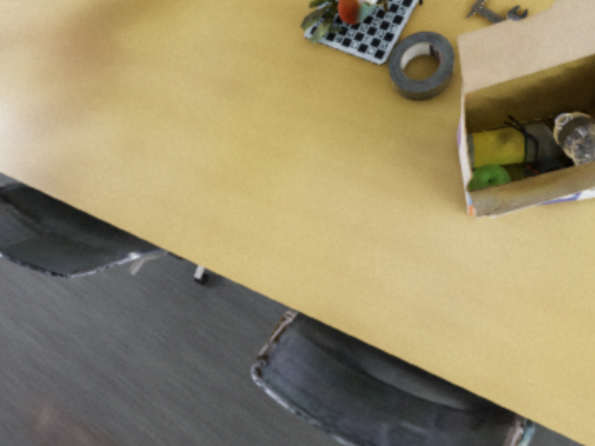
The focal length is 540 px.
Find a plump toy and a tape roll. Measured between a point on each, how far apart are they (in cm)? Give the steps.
Plump toy: at (355, 7), depth ≈ 111.2 cm
Tape roll: at (427, 43), depth ≈ 107.9 cm
Difference across the image ≈ 16.4 cm
Depth difference = 111.2 - 107.9 = 3.3 cm
Total distance = √(difference across the image² + depth difference²) = √(16.4² + 3.3²) = 16.7 cm
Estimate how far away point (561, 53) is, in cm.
81.7
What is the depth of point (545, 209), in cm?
102.1
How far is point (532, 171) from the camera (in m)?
0.966
